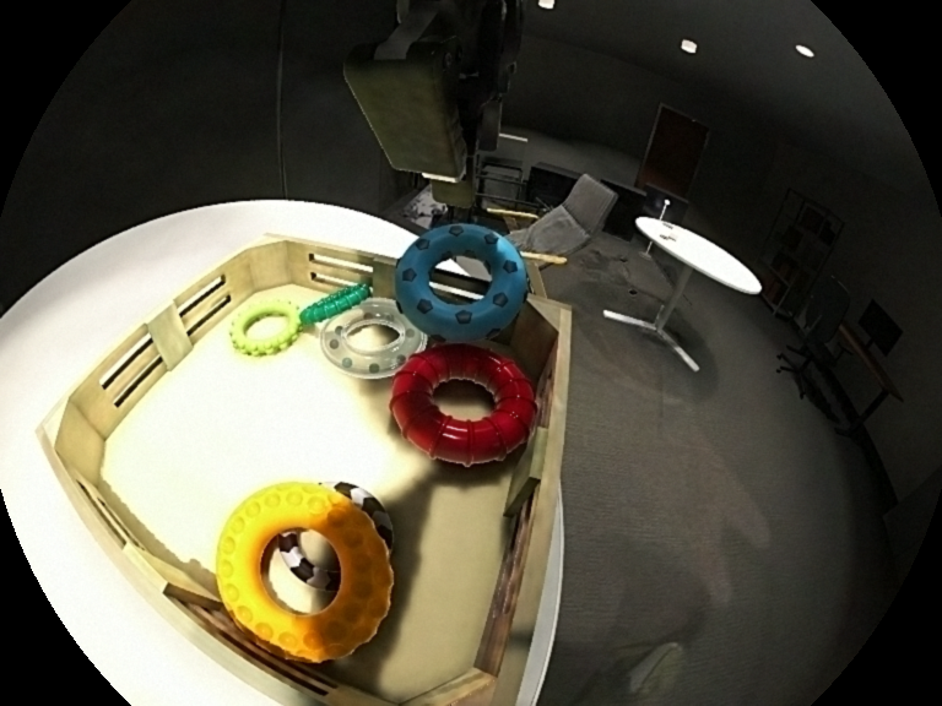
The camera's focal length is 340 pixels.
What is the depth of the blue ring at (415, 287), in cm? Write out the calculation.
Actual span ~ 9.2 cm
Opposite edges: (394, 283), (527, 283)
Span in the image = 527 - 394 = 133 px
Depth = focal length * actual span / span in the image = 340 * 9.2 / 133 = 23.5 cm
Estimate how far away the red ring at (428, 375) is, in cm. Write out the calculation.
Actual span ~ 8.9 cm
Opposite edges: (391, 393), (535, 416)
Span in the image = sqrt((535 - 391)**2 + (416 - 393)**2) = 146 px
Depth = focal length * actual span / span in the image = 340 * 8.9 / 146 = 20.7 cm
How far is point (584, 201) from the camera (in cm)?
179.1
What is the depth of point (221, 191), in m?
1.073
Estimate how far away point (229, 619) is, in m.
0.097
